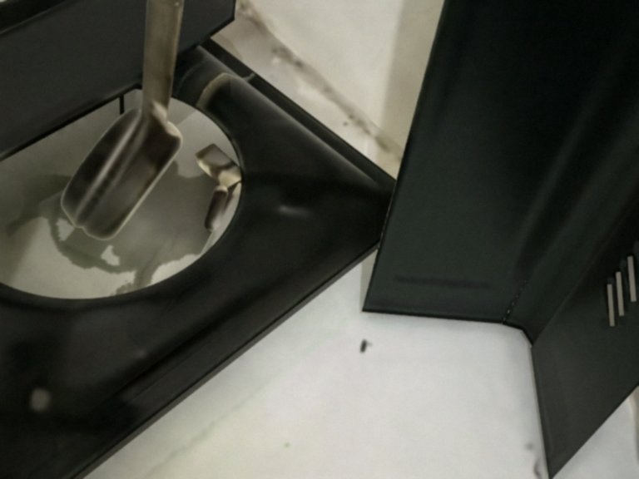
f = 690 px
Prompt: please estimate depth for the grey metal fixture at (116, 182)
Roughly is fine.
Response: The camera is 11 inches from the grey metal fixture at (116, 182).

Prompt: I want to know how far the point at (120, 150) is from the camera. Roughly is fine.
Response: The depth is 11 inches.

Prompt: Please report the distance between the lens and the point at (604, 41). Roughly is fine.
Response: 8 inches from the camera.

Prompt: distance from camera to the point at (435, 89)? Roughly is fine.
Response: The camera is 8 inches from the point at (435, 89).

Prompt: Does the point at (424, 299) fall at a range of less than 27 inches from the camera? (Y/N)
Response: Y

Prompt: What's the depth to the point at (245, 195)? Roughly is fine.
Response: 11 inches or so.

Prompt: Estimate the distance between the camera and the point at (334, 171). Roughly is fine.
Response: It's roughly 11 inches from the lens.

Prompt: Camera-to-point at (589, 131) range? Roughly is fine.
Response: Roughly 9 inches from the viewpoint.

